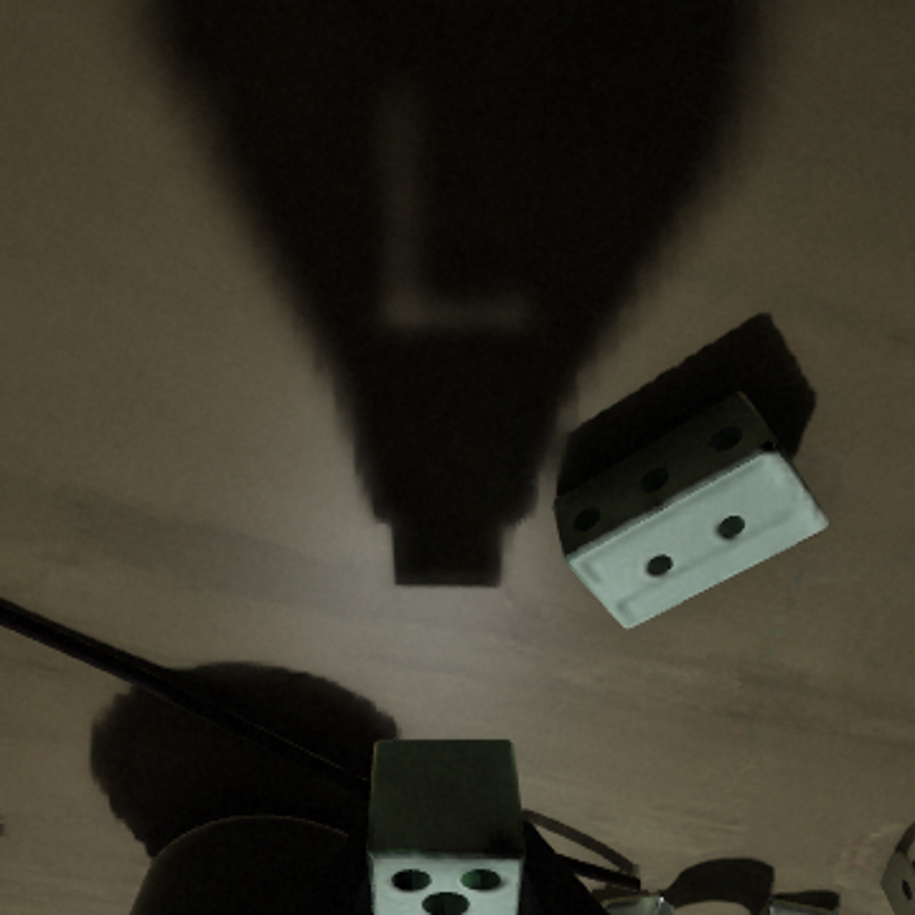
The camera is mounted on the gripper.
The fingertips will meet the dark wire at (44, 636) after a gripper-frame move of 3.1 in left, 0.8 in up and 1.5 in forward.
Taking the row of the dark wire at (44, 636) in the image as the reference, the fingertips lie below it.
